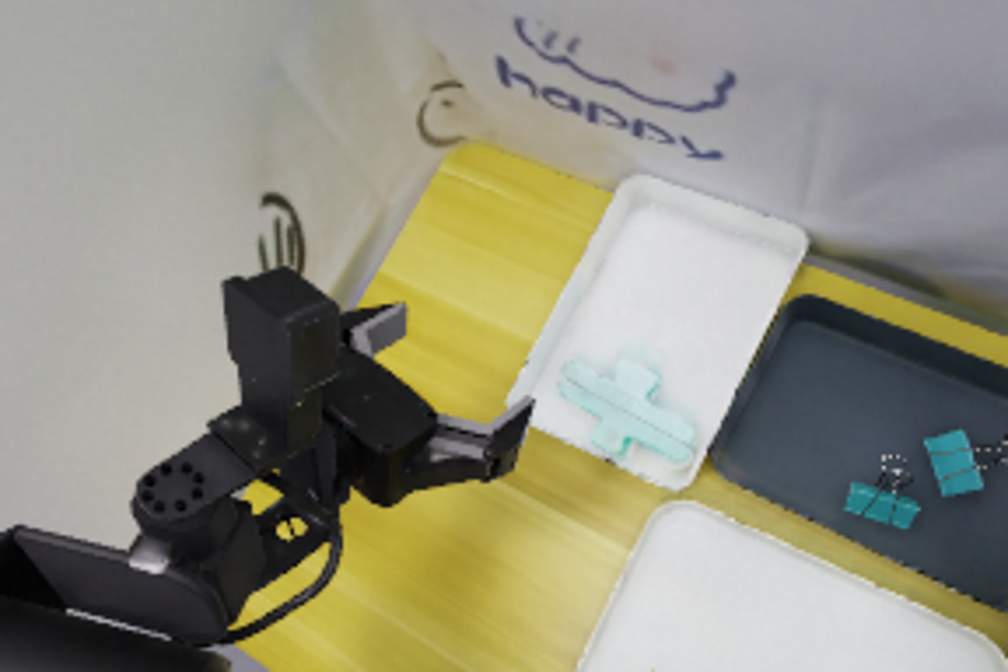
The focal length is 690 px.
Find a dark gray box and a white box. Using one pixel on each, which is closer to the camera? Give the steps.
Dark gray box: at (859, 379), depth ≈ 62.6 cm
White box: at (659, 281), depth ≈ 69.0 cm
Comparison: 62.6 < 69.0
Closer: dark gray box
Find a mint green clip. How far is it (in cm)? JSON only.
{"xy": [628, 383], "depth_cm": 65.6}
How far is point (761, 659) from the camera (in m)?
0.59
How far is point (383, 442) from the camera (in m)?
0.37
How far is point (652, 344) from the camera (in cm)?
67.7
